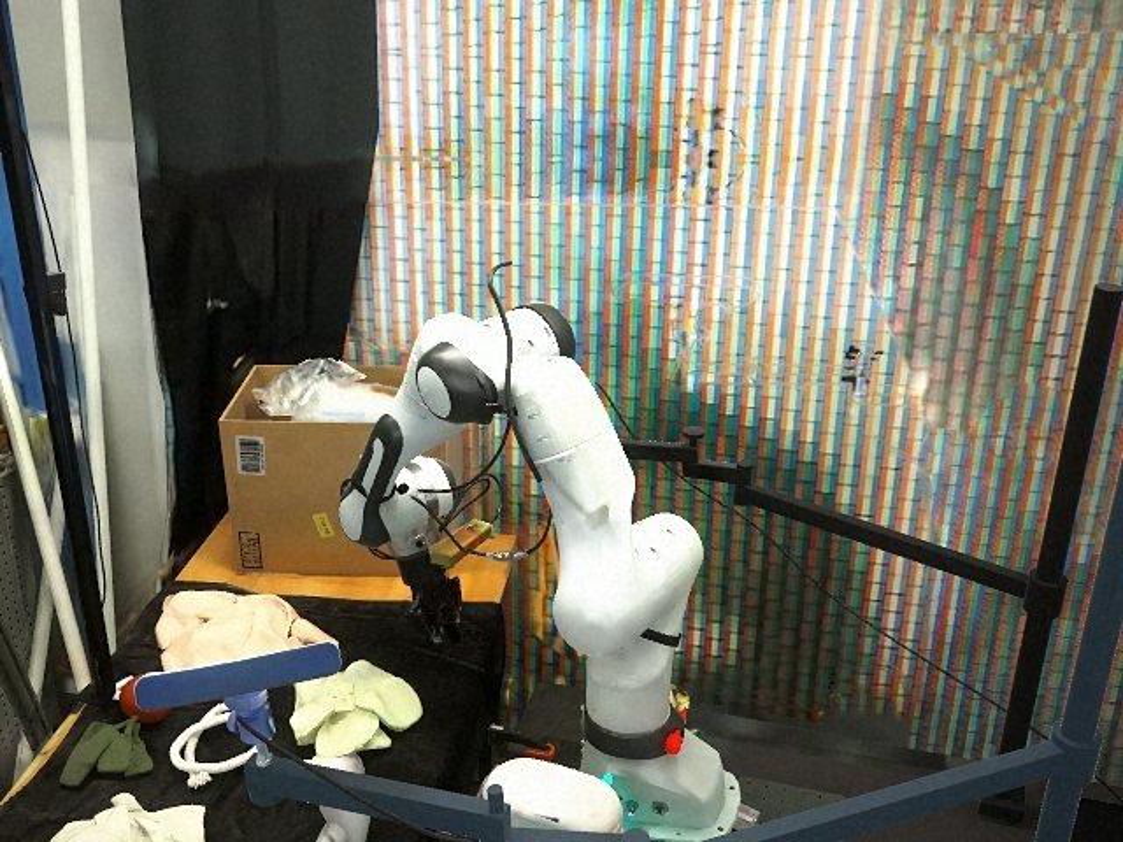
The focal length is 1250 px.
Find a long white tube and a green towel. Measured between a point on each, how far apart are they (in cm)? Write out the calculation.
Long white tube: at (79, 667), depth ≈ 265.7 cm
Green towel: at (358, 697), depth ≈ 189.3 cm
Gap in the image plane ≈ 72.6 cm
Depth gap = 265.7 − 189.3 = 76.4 cm
Straight-line distance = √(gap in the image plane² + depth gap²) = √(72.6² + 76.4²) = 105.4 cm
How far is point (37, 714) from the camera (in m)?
2.60
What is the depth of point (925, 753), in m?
1.88
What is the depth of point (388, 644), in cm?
209.8
